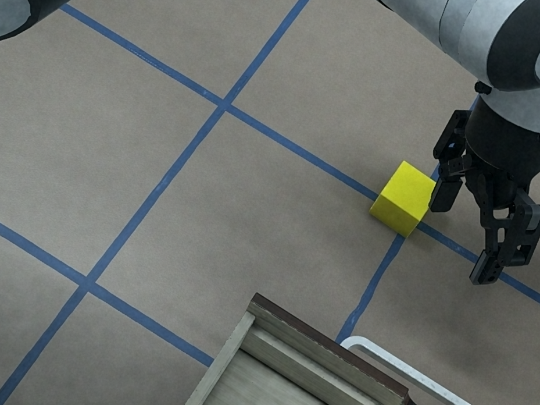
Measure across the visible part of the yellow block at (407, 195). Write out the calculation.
Real size ≈ 6.7 cm
Endpoints: (387, 225), (423, 174)
Size in the image = sqrt((423 - 387)^2 + (225 - 174)^2) = 62 px
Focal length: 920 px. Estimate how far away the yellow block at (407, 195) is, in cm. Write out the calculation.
Depth = focal length * real size / size in the image = 920 * 6.7 / 62 = 99.4 cm
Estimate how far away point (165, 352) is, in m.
0.864
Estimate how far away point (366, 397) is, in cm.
73.4
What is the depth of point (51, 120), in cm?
94.6
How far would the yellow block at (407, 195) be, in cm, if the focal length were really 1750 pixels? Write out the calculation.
Depth = focal length * real size / size in the image = 1750 * 6.7 / 62 = 189.1 cm
